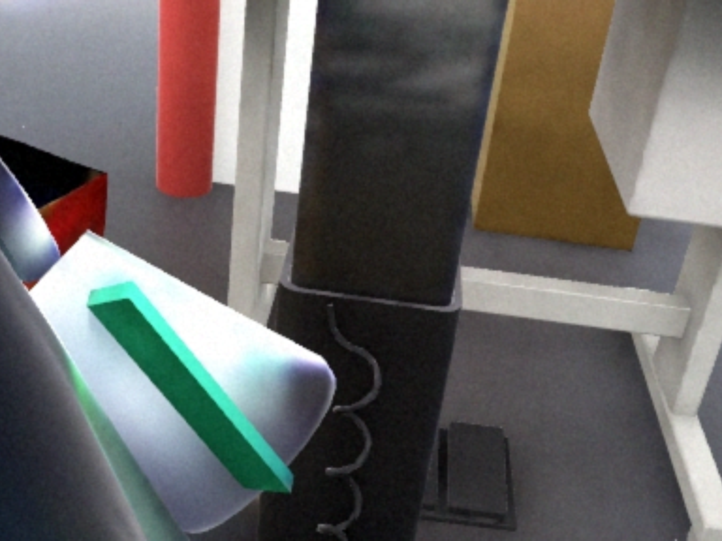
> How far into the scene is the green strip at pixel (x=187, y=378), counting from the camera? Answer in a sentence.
I'd say 277 mm.
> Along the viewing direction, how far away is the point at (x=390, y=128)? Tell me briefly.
777 mm.
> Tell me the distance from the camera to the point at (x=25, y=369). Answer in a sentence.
It's about 213 mm away.
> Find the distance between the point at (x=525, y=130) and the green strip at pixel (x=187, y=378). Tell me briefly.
About 2312 mm, straight-line.
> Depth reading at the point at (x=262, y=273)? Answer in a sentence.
It's 1871 mm away.
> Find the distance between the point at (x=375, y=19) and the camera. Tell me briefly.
736 mm from the camera.
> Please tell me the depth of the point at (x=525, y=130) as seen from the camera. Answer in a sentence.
It's 2508 mm away.
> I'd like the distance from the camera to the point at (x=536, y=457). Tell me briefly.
Depth: 1847 mm.
